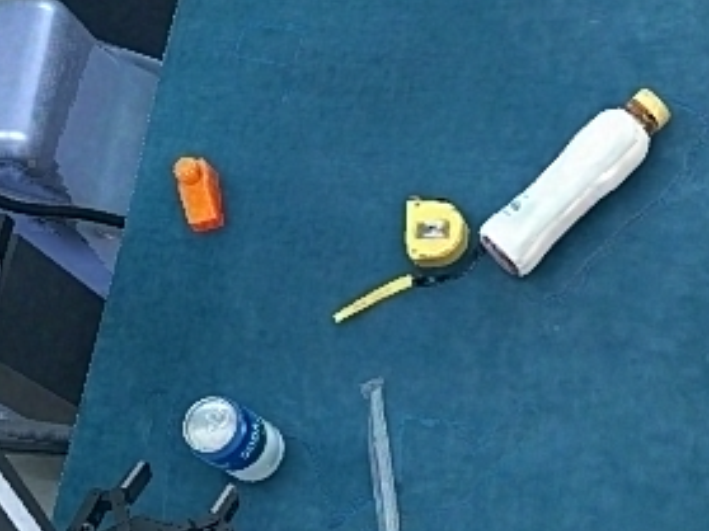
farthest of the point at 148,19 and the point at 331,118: The point at 148,19
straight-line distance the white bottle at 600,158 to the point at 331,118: 32 cm
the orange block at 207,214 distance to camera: 156 cm
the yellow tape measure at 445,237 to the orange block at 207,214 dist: 27 cm
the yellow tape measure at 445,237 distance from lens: 145 cm
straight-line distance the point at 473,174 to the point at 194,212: 30 cm
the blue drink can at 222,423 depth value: 136 cm
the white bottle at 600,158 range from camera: 140 cm
